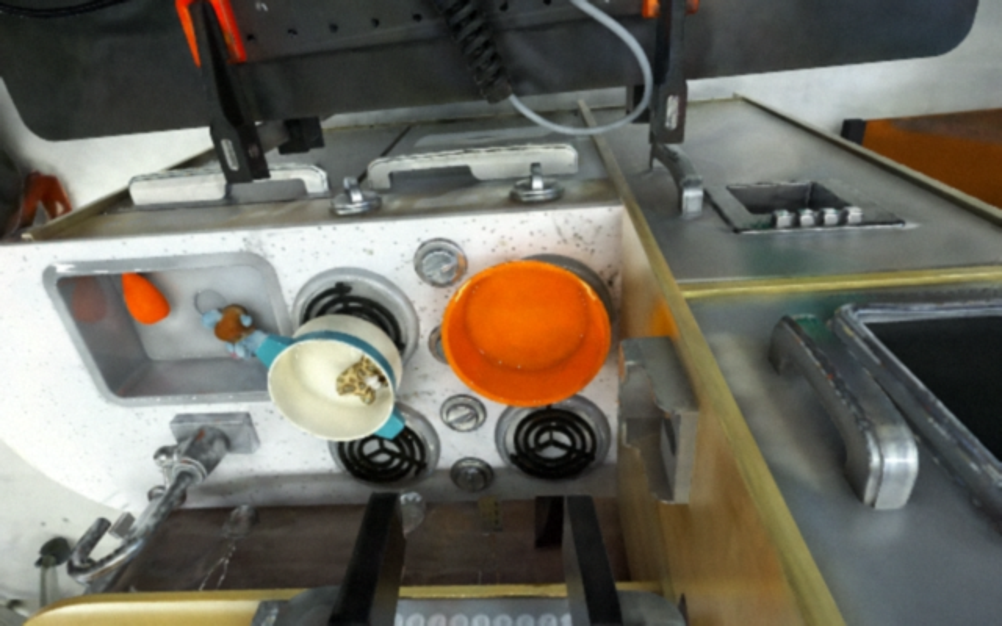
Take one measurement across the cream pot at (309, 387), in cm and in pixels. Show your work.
Actual span ≈ 12.8 cm
Edges: (267, 382), (400, 374)
Span in the image = √((400 - 267)² + (382 - 374)²) = 133 px
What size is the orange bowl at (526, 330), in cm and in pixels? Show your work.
Actual span ≈ 15.8 cm
Edges: (441, 333), (610, 333)
Span in the image = 610 - 441 = 169 px
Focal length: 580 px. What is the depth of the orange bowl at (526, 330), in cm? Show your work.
Depth = focal length × actual span / span in the image = 580 × 15.8 / 169 = 54.2 cm
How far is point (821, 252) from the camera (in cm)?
41.8
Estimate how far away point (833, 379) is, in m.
0.245
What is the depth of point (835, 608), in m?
0.185
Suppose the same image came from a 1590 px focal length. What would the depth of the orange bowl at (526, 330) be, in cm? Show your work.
Depth = focal length × actual span / span in the image = 1590 × 15.8 / 169 = 148.7 cm
